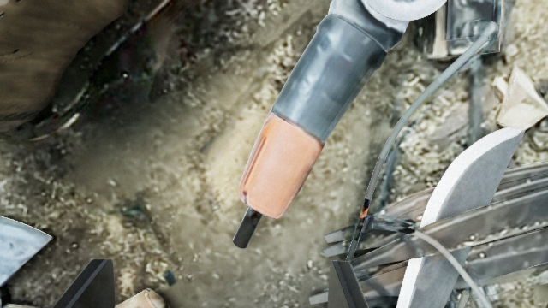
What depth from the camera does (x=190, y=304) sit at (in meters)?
0.413

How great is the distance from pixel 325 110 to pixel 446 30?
0.117 m

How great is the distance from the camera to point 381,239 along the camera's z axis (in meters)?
0.403

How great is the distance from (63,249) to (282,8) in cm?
30.5

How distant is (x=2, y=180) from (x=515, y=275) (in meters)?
0.514

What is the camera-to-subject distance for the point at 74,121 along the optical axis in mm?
369

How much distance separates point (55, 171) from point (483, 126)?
0.409 m

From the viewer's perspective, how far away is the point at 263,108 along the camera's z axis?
14.94 inches

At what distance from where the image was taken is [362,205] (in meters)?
0.388

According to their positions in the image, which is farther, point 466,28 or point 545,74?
point 545,74

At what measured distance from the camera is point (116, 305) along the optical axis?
39.3 centimetres

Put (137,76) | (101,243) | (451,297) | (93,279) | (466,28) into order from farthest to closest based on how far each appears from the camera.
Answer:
(451,297)
(101,243)
(137,76)
(466,28)
(93,279)

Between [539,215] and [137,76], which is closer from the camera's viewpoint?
[137,76]

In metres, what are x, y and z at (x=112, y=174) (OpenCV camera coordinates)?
(-0.151, 0.019, 0.380)

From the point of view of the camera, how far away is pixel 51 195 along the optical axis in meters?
0.379

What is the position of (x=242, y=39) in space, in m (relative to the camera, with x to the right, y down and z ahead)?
(-0.028, -0.103, 0.367)

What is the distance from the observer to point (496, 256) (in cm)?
41.2
